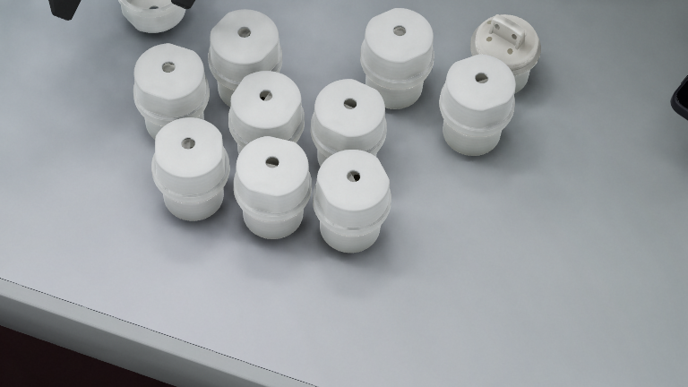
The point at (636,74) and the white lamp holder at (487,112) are 15 centimetres apart.
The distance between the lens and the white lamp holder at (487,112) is 98 centimetres.
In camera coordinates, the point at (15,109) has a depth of 103 centimetres.
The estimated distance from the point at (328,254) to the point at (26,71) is 26 centimetres.
